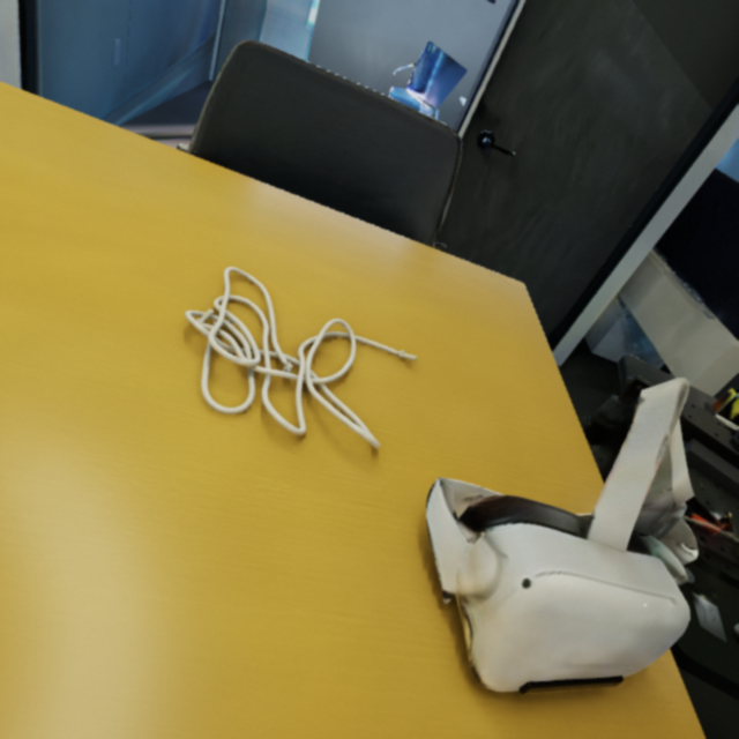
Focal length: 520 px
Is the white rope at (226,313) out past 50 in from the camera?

No.

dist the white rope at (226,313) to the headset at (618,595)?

18.0 in.

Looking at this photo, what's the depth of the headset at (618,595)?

14.0 in.

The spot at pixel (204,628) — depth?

13.5 in.

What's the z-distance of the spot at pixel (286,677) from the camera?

13.3 in.

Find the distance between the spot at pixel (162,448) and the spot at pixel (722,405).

34.4 in.

